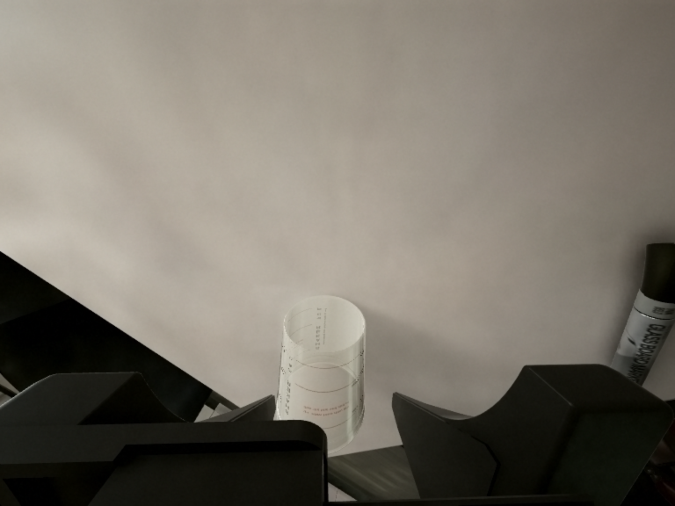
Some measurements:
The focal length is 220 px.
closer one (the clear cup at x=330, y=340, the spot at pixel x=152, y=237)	clear cup at x=330, y=340
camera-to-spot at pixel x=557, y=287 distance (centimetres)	15.6
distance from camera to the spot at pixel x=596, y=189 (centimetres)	12.4
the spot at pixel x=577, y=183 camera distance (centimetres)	12.5
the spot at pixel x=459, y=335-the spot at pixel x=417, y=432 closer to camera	spot at pixel x=417, y=432
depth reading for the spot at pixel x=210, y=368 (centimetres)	37.5
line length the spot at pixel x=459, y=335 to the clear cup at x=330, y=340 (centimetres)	12.2
